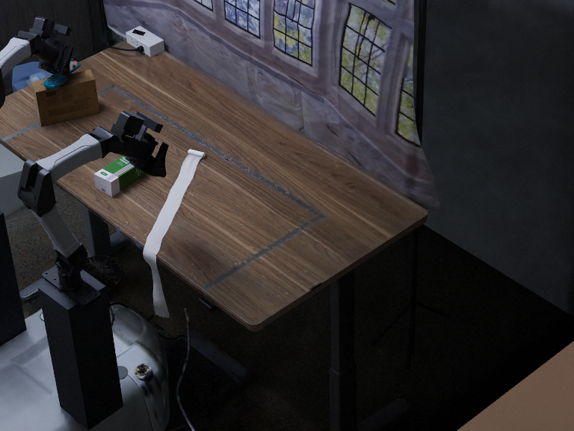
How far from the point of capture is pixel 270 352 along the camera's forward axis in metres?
5.10

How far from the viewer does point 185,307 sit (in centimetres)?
529.8

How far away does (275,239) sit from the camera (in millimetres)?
4250

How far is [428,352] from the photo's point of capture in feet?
16.64

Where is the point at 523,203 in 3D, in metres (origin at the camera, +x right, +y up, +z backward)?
(0.858, 0.045, -5.136)

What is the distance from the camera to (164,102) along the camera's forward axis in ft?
15.87

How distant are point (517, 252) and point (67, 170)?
204.8 cm

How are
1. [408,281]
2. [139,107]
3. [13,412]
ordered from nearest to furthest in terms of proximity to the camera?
1. [13,412]
2. [139,107]
3. [408,281]

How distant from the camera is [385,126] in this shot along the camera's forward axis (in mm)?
4328

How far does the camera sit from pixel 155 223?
4326 millimetres

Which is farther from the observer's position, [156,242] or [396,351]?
[396,351]

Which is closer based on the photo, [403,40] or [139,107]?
[403,40]

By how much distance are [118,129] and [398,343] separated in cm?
160.9

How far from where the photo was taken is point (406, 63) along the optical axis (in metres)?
4.17

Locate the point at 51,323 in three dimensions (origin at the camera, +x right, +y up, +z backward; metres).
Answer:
(-0.695, -0.318, -4.170)

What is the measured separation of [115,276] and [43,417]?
1.07 metres

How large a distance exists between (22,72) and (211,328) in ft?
4.90
